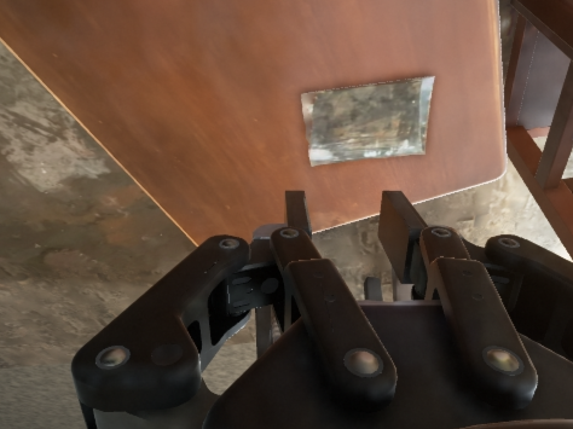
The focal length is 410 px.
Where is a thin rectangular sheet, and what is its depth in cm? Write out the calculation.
Position in the image: (336, 128)
Edges: (306, 130), (429, 115)
Span in the image = √((429 − 306)² + (130 − 115)²) = 124 px
True span ≈ 12.7 cm
Distance from the camera = focal length × true span / span in the image = 410 × 12.7 / 124 = 42.0 cm
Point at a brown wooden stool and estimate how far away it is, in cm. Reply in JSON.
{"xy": [108, 1], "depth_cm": 33.6}
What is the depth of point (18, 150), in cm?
105.3
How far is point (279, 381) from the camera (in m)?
0.077
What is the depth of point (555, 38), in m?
0.664
